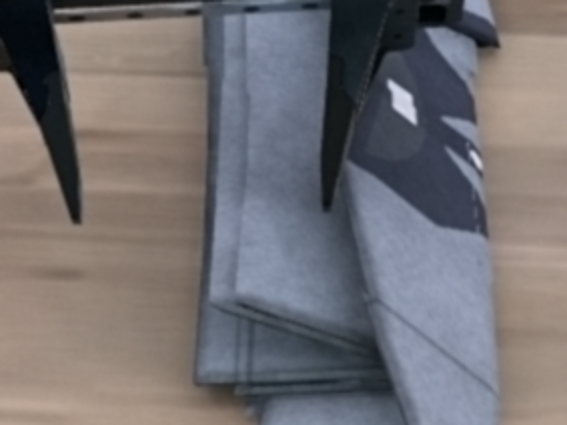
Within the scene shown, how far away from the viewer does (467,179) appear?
3.161 ft

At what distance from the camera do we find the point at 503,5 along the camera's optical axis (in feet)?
3.592

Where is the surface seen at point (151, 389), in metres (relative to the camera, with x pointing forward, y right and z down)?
(0.883, -0.045, 0.061)

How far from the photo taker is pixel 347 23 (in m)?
0.860

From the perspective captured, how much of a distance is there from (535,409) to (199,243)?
0.160 meters

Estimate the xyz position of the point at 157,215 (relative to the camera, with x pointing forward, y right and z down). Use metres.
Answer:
(0.976, -0.048, 0.001)

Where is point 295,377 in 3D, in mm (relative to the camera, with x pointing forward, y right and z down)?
(863, 4, 55)

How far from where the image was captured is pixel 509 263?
0.932m

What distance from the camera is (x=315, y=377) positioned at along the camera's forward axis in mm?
862

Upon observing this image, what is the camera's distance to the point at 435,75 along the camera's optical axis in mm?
1015

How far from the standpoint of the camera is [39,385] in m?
0.890

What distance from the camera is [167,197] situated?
3.234 feet

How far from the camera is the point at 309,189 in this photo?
91.7 cm
